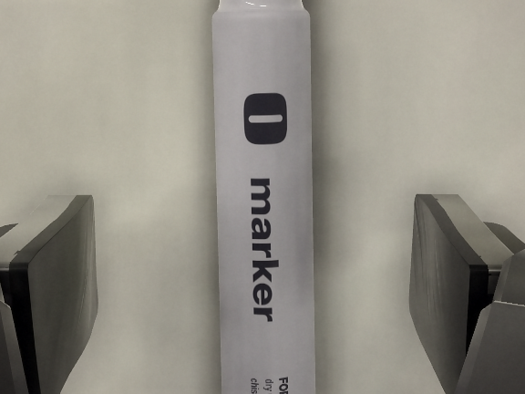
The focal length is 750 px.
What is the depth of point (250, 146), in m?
0.12
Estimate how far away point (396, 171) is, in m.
0.14
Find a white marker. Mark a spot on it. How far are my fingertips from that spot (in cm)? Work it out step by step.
Where the fingertips would meet: at (254, 243), depth: about 13.3 cm
White marker: at (244, 147), depth: about 12.1 cm
Forward = object depth - fingertip depth = 12.1 - 13.3 = -1.2 cm
Right of the fingertips: about -0.1 cm
Down from the fingertips: about -1.6 cm
Distance = sqrt(forward^2 + right^2 + down^2) = sqrt((-1.2)^2 + (-0.1)^2 + (-1.6)^2) = 2.0 cm
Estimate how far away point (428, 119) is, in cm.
13.7
